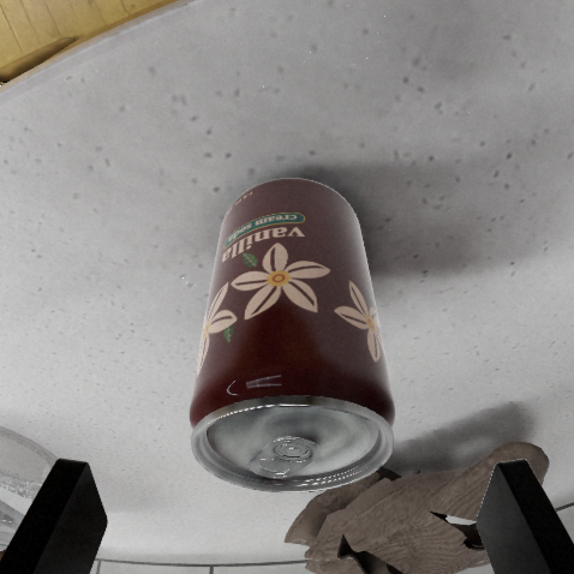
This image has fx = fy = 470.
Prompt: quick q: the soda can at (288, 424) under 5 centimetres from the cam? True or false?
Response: False.

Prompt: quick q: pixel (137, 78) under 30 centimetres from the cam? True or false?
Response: True.

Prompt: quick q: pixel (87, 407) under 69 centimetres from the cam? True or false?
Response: True.

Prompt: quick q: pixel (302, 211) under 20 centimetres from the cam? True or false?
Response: True.

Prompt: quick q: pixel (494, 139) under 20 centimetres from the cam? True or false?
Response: True.

